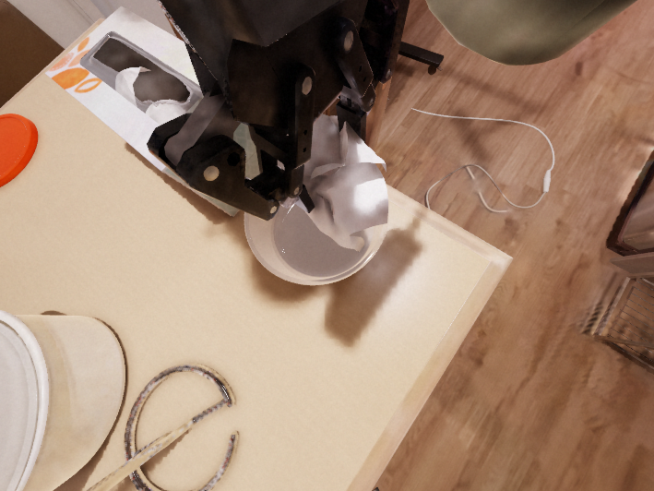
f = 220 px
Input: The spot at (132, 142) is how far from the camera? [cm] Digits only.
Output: 21.1
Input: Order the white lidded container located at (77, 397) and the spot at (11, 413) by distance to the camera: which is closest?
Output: spot at (11, 413)
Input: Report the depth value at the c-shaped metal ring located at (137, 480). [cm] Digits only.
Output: 24.4
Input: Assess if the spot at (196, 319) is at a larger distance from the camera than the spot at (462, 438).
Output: No.
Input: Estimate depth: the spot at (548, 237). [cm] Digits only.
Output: 96.0
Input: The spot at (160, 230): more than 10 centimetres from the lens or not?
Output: Yes.
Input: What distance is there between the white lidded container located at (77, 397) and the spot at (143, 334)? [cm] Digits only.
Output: 7.5
